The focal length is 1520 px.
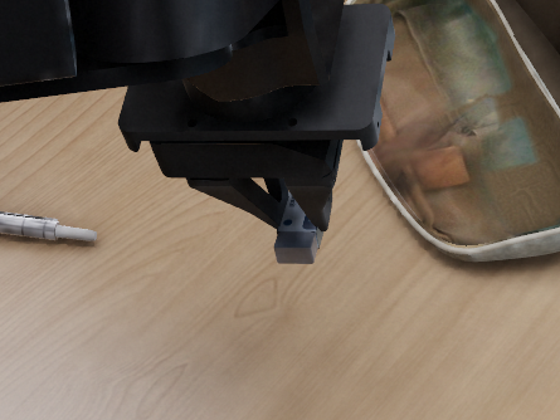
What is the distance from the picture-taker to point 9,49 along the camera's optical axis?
1.516ft

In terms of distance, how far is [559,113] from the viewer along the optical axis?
782 mm

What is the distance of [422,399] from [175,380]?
4.40 inches

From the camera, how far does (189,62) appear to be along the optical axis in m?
0.479

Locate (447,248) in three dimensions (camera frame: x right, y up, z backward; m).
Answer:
(0.081, -0.019, -0.734)

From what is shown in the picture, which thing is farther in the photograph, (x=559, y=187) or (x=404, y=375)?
(x=559, y=187)

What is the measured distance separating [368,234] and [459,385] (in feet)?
0.354

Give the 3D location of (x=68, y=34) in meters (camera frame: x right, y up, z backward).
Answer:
(-0.064, 0.053, -0.464)

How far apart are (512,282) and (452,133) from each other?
0.348ft

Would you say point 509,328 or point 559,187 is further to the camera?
point 559,187

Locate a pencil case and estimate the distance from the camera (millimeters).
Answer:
(539, 77), 804 millimeters

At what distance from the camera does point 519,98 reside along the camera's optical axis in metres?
0.813

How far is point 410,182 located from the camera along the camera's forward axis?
77.7 cm

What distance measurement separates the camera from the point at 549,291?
0.724 meters

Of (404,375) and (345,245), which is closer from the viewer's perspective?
(404,375)

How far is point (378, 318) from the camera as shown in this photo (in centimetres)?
71.4

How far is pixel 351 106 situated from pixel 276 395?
0.536 ft

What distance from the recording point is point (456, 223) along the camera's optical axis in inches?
29.62
